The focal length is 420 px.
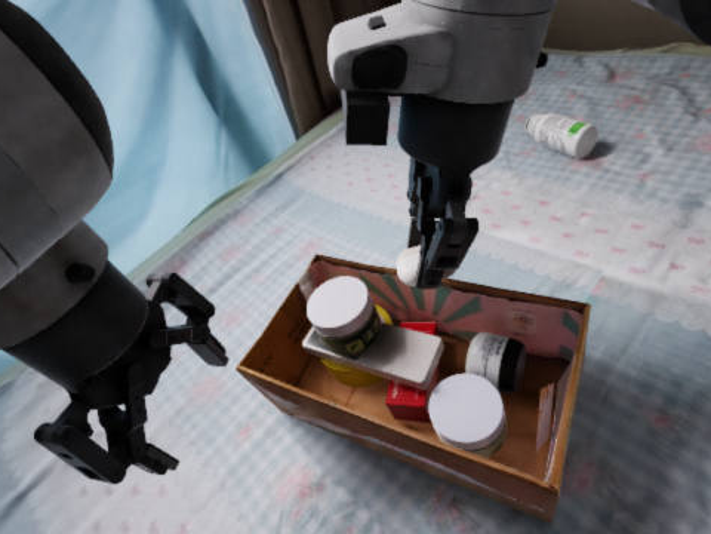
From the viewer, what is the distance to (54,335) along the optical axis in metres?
0.23

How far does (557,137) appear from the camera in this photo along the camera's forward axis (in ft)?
2.08

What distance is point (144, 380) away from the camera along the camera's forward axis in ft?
0.97

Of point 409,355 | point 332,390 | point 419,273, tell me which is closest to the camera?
point 419,273

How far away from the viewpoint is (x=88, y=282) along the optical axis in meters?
0.24

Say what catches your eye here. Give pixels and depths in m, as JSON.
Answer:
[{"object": "yellow tape roll", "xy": [362, 380], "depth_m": 0.467}, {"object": "white remote", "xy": [406, 356], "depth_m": 0.418}, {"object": "white pill bottle", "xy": [571, 135], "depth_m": 0.617}]

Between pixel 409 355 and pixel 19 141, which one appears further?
pixel 409 355

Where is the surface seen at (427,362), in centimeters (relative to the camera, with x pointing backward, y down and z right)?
(-40.6, 9.3, 7.0)

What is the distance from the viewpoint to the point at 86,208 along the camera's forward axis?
0.16 m

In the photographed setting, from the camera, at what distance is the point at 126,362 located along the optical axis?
0.29 metres

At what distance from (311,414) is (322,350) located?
6.6cm

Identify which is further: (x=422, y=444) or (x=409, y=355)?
(x=409, y=355)

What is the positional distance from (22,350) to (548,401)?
1.174ft

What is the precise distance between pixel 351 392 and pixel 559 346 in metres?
0.22

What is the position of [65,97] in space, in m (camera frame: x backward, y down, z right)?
(-0.137, -0.055, -0.093)

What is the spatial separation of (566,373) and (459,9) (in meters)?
0.28

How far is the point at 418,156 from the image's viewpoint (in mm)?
287

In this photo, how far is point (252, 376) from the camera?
42.1 centimetres
